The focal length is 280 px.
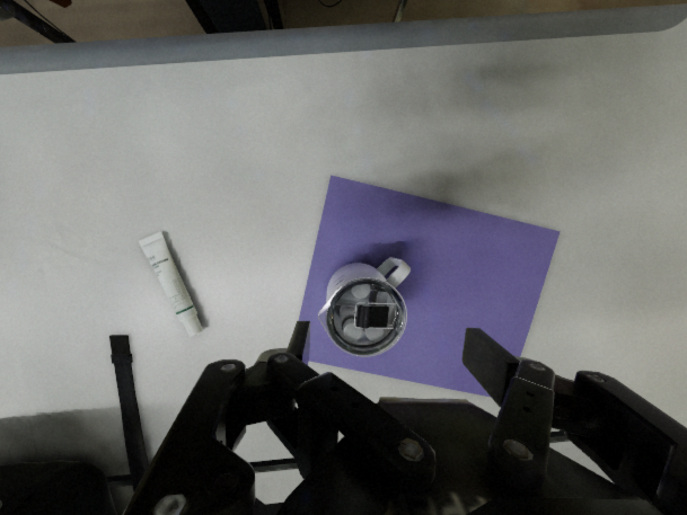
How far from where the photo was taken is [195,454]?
0.07 m

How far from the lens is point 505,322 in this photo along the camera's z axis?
408 mm

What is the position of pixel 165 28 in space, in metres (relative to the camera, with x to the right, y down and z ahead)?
(-0.622, -0.799, 0.974)

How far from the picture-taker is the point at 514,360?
0.12 meters

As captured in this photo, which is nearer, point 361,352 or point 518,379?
point 518,379

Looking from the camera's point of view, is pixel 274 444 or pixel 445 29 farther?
pixel 274 444

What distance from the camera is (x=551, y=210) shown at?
39.0 centimetres

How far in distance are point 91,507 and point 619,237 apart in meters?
0.82

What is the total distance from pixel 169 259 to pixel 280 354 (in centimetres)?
32.8

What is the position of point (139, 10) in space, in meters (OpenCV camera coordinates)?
(-0.704, -0.852, 0.963)

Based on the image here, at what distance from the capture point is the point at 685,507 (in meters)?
0.06

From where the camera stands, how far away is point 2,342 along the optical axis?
0.38m

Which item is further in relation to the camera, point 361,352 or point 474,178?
point 474,178

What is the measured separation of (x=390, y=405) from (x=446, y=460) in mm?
23

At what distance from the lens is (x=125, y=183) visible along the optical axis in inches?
14.21

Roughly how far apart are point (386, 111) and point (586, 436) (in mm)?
365

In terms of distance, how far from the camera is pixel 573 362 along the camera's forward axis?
425 millimetres

